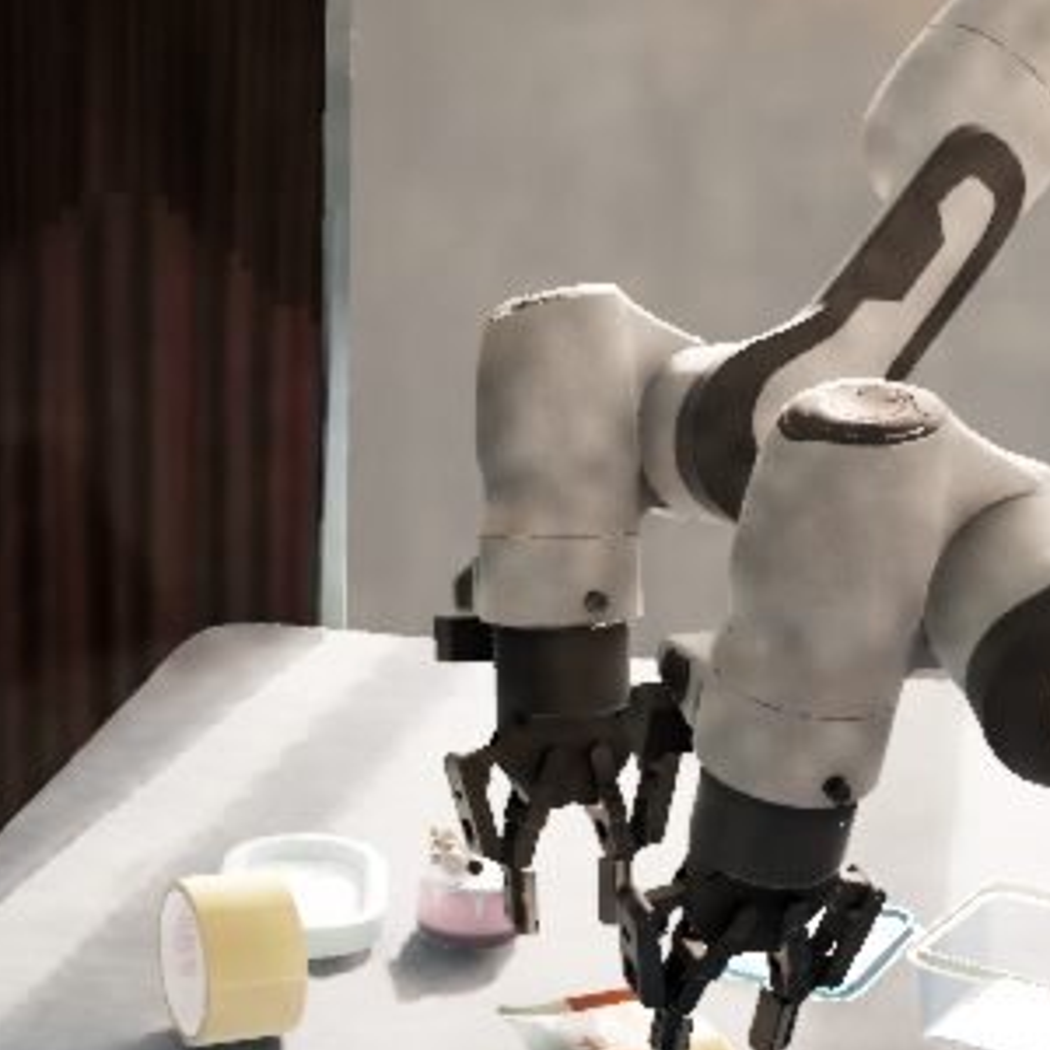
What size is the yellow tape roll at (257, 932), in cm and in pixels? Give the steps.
Physical size ≈ 8.7 cm
Edge pixels: (222, 875), (242, 1039)
Apparent size = √((242 − 222)² + (1039 − 875)²) = 165 px
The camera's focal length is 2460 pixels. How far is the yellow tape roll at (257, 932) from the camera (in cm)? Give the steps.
Depth = focal length × physical size / apparent size = 2460 × 8.7 / 165 = 129.7 cm
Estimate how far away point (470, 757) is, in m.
1.324
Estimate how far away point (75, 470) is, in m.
2.053
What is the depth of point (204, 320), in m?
2.025
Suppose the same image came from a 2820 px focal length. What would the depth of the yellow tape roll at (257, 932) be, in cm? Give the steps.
Depth = focal length × physical size / apparent size = 2820 × 8.7 / 165 = 148.7 cm
